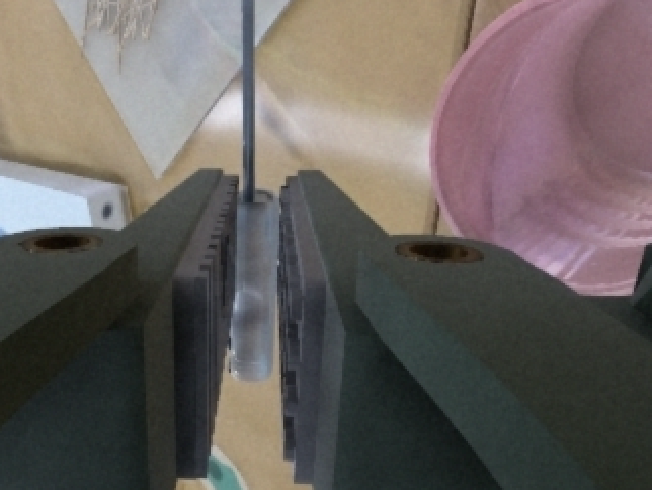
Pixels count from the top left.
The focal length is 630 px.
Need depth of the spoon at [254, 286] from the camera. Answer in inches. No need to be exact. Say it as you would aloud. Five inches.
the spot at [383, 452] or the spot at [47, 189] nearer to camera The spot at [383, 452].
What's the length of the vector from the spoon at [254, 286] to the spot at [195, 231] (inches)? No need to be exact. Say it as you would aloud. Two inches.
